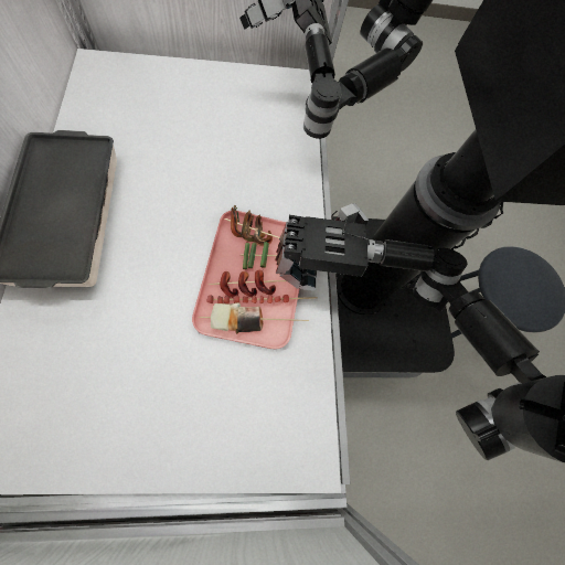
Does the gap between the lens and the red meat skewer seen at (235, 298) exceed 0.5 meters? Yes
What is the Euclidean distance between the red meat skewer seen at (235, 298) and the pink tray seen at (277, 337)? 0.123 meters
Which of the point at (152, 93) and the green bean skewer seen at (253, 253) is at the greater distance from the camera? The point at (152, 93)
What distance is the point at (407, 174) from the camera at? 1.890 meters
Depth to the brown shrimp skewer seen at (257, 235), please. 0.788 meters
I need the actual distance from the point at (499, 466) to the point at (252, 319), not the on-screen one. 1.356 meters
